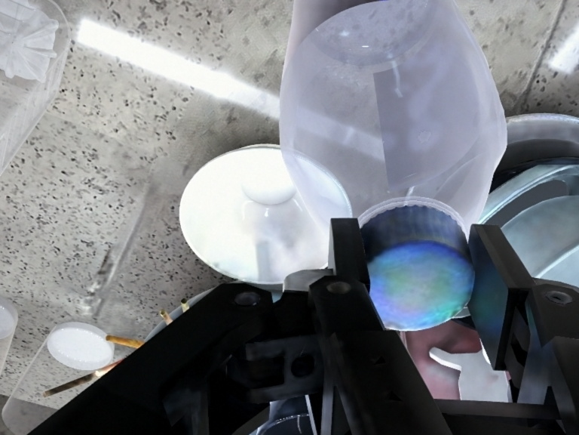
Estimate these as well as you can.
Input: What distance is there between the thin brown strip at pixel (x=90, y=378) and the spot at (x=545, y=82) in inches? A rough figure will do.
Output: It comes to 15 inches.
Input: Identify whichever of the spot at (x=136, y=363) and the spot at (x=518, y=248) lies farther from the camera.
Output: That's the spot at (x=518, y=248).
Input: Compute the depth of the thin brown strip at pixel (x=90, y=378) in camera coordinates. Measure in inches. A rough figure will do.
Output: Somewhere near 17 inches.
